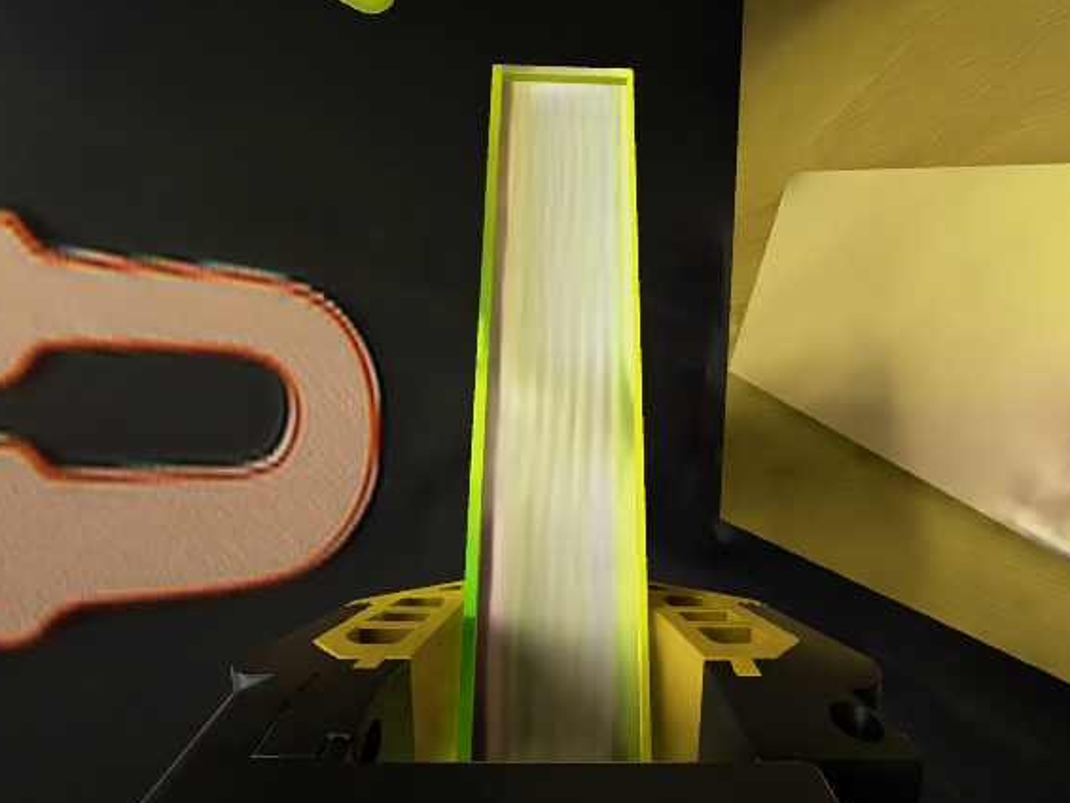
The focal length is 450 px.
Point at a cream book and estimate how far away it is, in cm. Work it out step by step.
Pixel: (989, 324)
Endpoints: (1000, 166), (1011, 530)
Span in pixels = sqrt((1011 - 1000)**2 + (530 - 166)**2) = 364 px
Physical span ~ 19.1 cm
Depth = focal length * physical span / span in pixels = 450 * 19.1 / 364 = 23.6 cm
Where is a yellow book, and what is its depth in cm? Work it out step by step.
Pixel: (578, 294)
Endpoints: (473, 412), (641, 412)
Span in pixels = 641 - 473 = 168 px
Physical span ~ 3.8 cm
Depth = focal length * physical span / span in pixels = 450 * 3.8 / 168 = 10.2 cm
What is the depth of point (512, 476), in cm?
10.3
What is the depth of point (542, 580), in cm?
9.9
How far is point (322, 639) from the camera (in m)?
0.08
